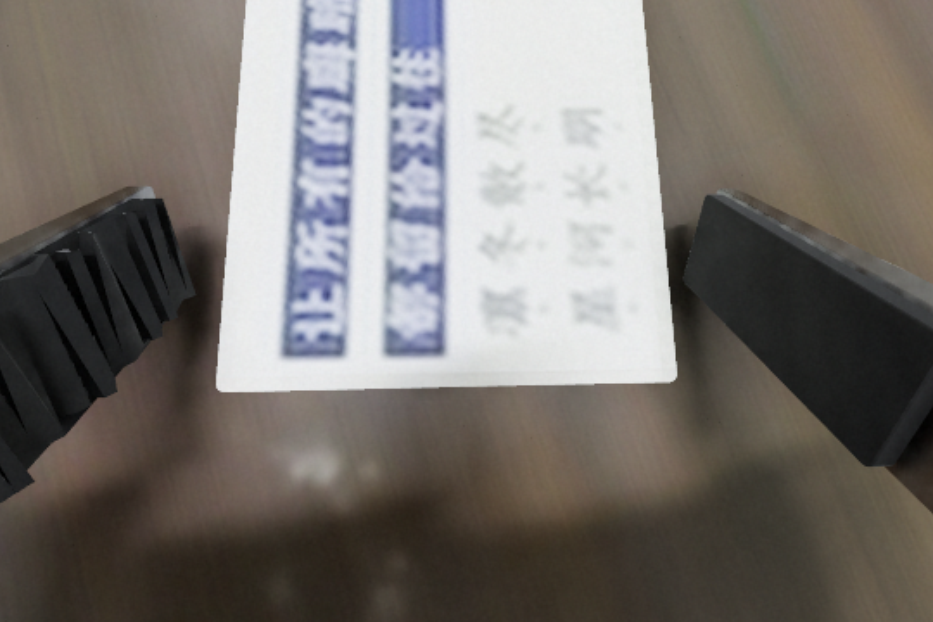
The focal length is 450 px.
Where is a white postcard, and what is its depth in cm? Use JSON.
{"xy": [533, 203], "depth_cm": 10.0}
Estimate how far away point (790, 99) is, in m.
0.113
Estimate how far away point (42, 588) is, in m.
0.082
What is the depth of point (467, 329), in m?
0.094
